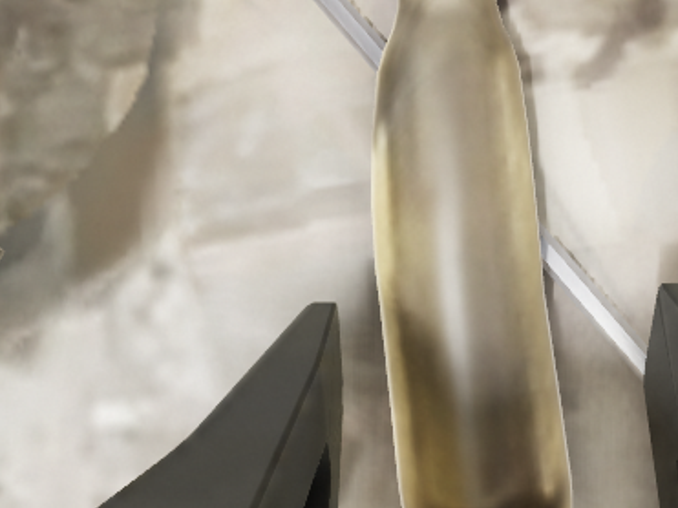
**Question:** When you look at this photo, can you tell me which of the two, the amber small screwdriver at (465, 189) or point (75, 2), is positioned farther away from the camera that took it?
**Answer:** Probably point (75, 2).

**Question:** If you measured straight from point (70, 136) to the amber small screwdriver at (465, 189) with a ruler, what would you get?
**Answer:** Around 2.4 in, point to point.

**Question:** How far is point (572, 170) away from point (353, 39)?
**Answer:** Close to 1.3 in.

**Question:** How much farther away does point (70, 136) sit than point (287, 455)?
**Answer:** It's 2.5 in farther away.

